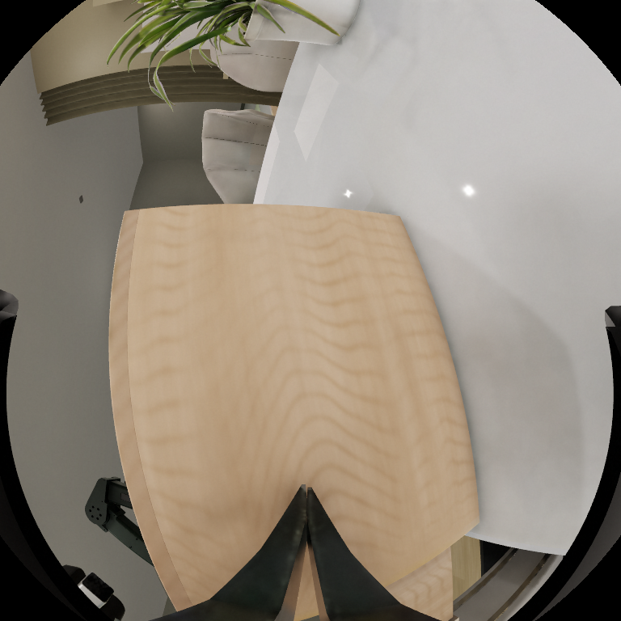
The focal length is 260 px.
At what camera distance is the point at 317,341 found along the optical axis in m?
0.140

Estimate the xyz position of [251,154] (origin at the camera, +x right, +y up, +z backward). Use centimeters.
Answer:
(-22.4, 59.6, -87.4)

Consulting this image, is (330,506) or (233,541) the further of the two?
(330,506)

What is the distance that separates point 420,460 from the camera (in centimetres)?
13.2

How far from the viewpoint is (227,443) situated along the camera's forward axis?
10.7 cm

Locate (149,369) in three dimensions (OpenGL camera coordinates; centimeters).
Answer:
(-7.6, -2.8, -10.7)

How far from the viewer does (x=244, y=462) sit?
0.106 metres

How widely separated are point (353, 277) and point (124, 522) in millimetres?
661

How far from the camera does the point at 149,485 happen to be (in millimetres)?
87

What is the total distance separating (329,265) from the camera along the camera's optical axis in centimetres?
16.1

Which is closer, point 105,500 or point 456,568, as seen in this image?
point 105,500

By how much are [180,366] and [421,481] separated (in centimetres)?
15.1

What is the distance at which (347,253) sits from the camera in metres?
0.170

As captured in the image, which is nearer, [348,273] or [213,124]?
[348,273]

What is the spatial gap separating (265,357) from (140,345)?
0.209 feet

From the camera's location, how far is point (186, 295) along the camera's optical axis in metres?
0.126

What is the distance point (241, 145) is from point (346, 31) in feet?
2.392
